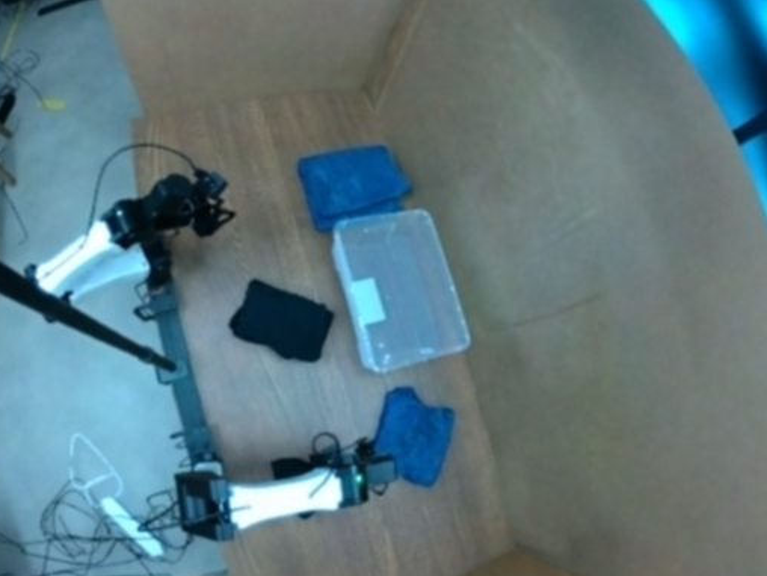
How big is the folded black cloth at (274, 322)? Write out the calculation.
Physical size ≈ 20.8 cm
Opposite edges: (241, 316), (324, 333)
Apparent size = √((324 − 241)² + (333 − 316)²) = 85 px
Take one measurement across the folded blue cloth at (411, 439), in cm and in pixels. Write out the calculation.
Physical size ≈ 20.3 cm
Opposite edges: (403, 475), (421, 402)
Apparent size = √((421 − 403)² + (475 − 402)²) = 75 px
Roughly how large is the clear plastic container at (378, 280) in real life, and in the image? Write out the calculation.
Physical size ≈ 39.0 cm
Opposite edges: (377, 214), (418, 360)
Apparent size = √((418 − 377)² + (360 − 214)²) = 152 px
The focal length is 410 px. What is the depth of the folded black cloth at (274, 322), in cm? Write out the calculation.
Distance = focal length × physical size / apparent size = 410 × 20.8 / 85 = 100.3 cm
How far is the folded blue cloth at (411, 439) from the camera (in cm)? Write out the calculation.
Distance = focal length × physical size / apparent size = 410 × 20.3 / 75 = 111.0 cm
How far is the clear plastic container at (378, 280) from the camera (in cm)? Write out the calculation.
Distance = focal length × physical size / apparent size = 410 × 39.0 / 152 = 105.2 cm
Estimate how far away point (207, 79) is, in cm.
102.8
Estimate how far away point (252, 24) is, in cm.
86.8
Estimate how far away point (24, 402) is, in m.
1.545
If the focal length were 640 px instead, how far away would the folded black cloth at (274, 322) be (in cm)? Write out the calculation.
Distance = focal length × physical size / apparent size = 640 × 20.8 / 85 = 156.6 cm
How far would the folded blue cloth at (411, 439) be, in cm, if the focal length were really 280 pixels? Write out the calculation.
Distance = focal length × physical size / apparent size = 280 × 20.3 / 75 = 75.8 cm
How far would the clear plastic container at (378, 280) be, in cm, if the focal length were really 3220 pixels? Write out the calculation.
Distance = focal length × physical size / apparent size = 3220 × 39.0 / 152 = 826.2 cm
